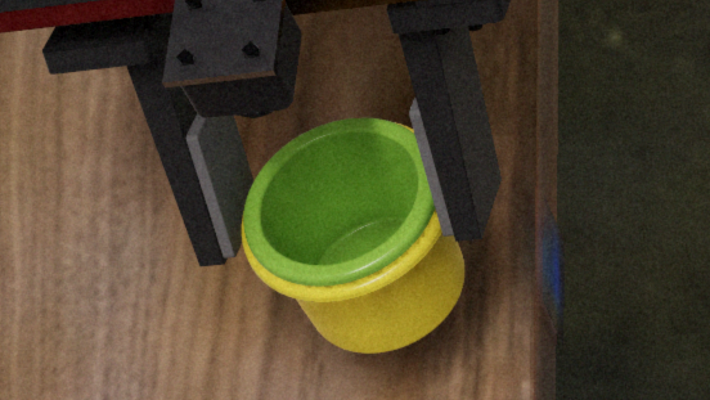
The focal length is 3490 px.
**Question:** Find out if the small green yellow cup near (310, 210) is farther than 50 cm from the camera
1: Yes
2: No
**Answer:** 1

**Question:** Which lies at a shorter distance from the camera: the small yellow green container near (392, 320) or the spot at (663, 332)?
1: the small yellow green container near (392, 320)
2: the spot at (663, 332)
**Answer:** 1

**Question:** Which is closer: the spot at (560, 365), the spot at (494, 8)?
1: the spot at (560, 365)
2: the spot at (494, 8)
**Answer:** 2

**Question:** What is the depth value of the spot at (302, 381)?
1: 201.0 cm
2: 92.8 cm
3: 435.2 cm
**Answer:** 2

**Question:** Measure the straight-line distance from the small yellow green container near (392, 320) to the small green yellow cup near (310, 210).
1: 4.1 cm
2: 1.4 cm
3: 2.4 cm
**Answer:** 1

**Question:** distance from the spot at (214, 233) to the spot at (302, 381)?
1: 7.3 cm
2: 4.6 cm
**Answer:** 1

**Question:** Give me the direct distance from the spot at (30, 130) to the spot at (663, 332).
1: 40.0 cm
2: 75.7 cm
**Answer:** 2

